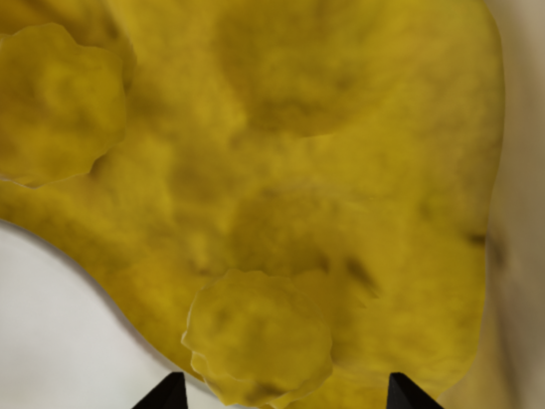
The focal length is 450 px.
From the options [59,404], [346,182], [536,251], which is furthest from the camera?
[59,404]

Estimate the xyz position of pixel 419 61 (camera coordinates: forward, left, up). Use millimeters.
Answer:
(96, -31, 31)

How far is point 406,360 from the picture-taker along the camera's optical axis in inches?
5.14

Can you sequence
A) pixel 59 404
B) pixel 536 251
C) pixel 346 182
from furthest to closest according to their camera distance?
pixel 59 404 > pixel 346 182 > pixel 536 251

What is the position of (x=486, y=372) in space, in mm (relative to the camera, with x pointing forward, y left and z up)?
(117, -56, -44)

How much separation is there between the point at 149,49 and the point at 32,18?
1.55 inches

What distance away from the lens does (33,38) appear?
0.358 feet

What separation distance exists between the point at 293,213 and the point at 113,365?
75 mm

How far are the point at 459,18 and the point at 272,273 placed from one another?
0.087 meters

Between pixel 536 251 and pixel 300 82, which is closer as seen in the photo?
pixel 536 251

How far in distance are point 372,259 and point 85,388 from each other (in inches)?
3.98

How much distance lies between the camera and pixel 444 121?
0.322 ft

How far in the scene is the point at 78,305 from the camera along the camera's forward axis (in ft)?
0.454

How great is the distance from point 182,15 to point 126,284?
0.274 ft

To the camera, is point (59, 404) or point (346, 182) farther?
point (59, 404)

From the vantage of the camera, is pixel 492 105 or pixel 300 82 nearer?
pixel 492 105

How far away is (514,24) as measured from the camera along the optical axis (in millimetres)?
90

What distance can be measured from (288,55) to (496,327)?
0.086 m

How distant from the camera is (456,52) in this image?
0.093 meters

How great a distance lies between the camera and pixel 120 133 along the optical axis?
119 mm

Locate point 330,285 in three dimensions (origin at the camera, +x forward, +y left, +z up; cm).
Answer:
(14.0, -1.8, -2.5)

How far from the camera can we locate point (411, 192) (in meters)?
0.108

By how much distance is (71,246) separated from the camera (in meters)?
0.142
